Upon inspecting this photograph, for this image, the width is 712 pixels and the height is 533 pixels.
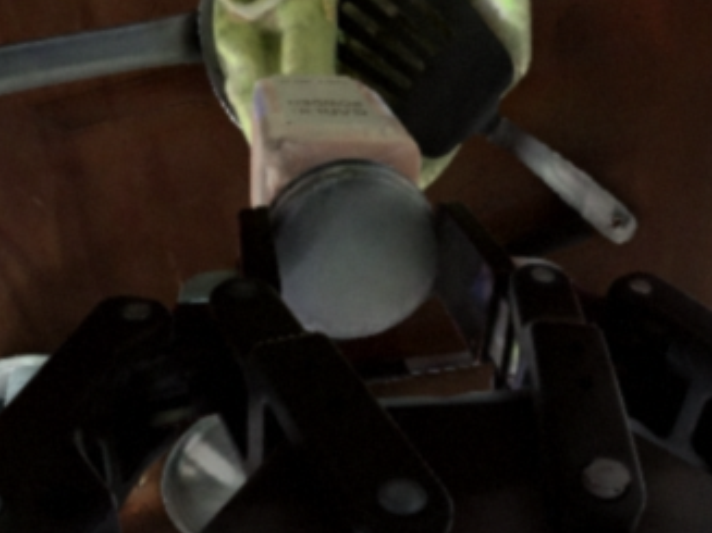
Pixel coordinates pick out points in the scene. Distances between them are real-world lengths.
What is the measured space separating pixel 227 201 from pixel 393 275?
0.284 metres

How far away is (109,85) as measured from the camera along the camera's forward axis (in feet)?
1.283

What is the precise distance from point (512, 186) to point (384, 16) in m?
0.191

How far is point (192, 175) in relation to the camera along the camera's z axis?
429 millimetres

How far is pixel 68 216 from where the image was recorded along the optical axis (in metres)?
0.421

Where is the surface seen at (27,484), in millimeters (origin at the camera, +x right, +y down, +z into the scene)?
(-38, 27, 79)

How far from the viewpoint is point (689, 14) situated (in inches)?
18.18

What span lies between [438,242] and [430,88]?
18.6 cm

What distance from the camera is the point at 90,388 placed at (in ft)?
0.322

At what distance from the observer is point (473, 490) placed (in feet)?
0.292

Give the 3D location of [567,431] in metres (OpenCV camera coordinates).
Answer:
(0.027, 0.021, 0.091)

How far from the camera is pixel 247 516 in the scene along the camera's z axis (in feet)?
0.272

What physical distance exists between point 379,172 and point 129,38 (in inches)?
7.58

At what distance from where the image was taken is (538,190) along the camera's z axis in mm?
494
